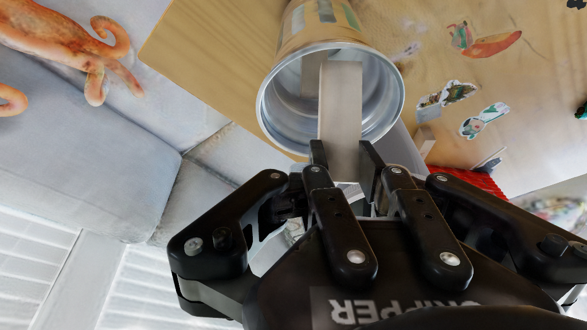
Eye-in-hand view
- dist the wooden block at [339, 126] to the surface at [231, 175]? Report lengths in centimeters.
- 122.1 cm
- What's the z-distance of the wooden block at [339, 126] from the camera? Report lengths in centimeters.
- Estimated at 16.6 cm.
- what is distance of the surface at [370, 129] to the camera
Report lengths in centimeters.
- Estimated at 21.6 cm.
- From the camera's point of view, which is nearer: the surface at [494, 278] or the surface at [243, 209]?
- That's the surface at [494, 278].
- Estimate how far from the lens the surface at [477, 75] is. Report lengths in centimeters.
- The surface at [477, 75] sits about 31.0 cm away.
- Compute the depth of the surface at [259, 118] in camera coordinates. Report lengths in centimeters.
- It's about 19.0 cm away.
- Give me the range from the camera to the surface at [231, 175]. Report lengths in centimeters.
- Somewhere near 134.1 cm.
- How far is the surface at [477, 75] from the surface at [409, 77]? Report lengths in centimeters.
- 7.6 cm
